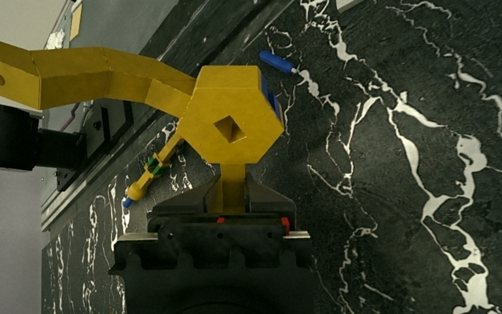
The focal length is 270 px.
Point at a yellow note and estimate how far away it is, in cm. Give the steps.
Pixel: (77, 21)
Endpoints: (74, 38), (78, 7)
Span in pixels = √((78 - 74)² + (38 - 7)²) = 31 px
Actual span ≈ 8.1 cm
Distance from the camera = focal length · actual span / span in pixels = 270 · 8.1 / 31 = 70.5 cm
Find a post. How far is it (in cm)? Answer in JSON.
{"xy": [137, 186], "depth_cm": 34.1}
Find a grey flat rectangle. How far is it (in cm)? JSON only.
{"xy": [67, 29], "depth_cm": 69.8}
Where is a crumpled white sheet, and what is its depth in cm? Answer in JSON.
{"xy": [55, 41], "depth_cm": 73.5}
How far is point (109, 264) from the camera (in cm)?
39.4
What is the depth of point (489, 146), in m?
0.14
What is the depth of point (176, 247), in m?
0.11
